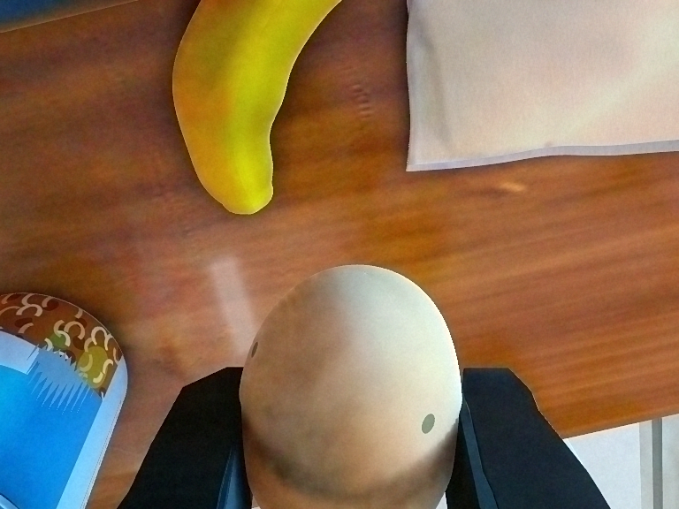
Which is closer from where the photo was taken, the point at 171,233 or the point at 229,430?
the point at 229,430

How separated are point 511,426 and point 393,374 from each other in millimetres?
25

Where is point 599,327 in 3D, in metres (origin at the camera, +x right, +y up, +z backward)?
(0.093, -0.026, -0.232)

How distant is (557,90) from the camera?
194mm

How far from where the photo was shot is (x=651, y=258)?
0.731 ft

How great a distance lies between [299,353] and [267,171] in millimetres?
93

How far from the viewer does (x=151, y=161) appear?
19.6 cm

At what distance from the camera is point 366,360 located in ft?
0.31

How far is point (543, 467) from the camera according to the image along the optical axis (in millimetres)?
99

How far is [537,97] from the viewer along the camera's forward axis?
7.64 inches

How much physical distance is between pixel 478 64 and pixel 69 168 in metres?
0.12

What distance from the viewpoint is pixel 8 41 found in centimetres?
18.0

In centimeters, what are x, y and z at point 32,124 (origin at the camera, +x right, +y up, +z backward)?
(-8.9, 3.8, -18.9)

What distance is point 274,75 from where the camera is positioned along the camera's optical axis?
0.547ft

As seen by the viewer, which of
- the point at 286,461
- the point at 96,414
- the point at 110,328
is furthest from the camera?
the point at 110,328

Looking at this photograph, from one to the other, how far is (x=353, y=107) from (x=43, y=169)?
0.309ft

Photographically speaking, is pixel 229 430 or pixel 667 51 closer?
pixel 229 430
